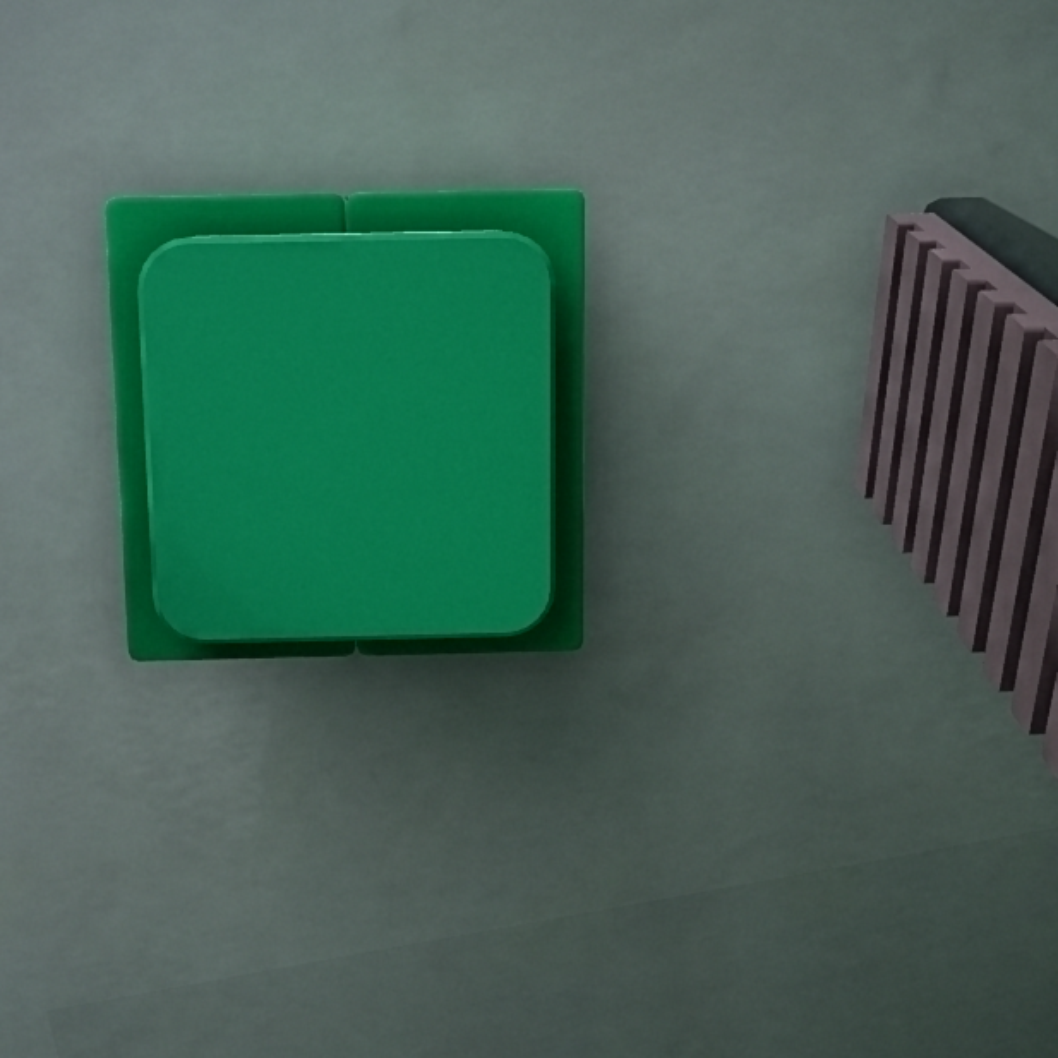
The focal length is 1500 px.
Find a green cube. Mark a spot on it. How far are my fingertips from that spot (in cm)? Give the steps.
Where the fingertips would meet: pixel (384, 330), depth ≈ 10.8 cm
Green cube: pixel (271, 355), depth ≈ 9.6 cm
Forward = object depth - fingertip depth = 9.6 - 10.8 = -1.2 cm
Right of the fingertips ≈ -0.7 cm
Down from the fingertips ≈ 0.3 cm
Total distance = √(forward² + right² + down²) = √((-1.2)² + (-0.7)² + 0.3²) = 1.4 cm
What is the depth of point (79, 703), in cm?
14.5
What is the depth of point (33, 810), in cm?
14.6
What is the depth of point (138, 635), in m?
0.104
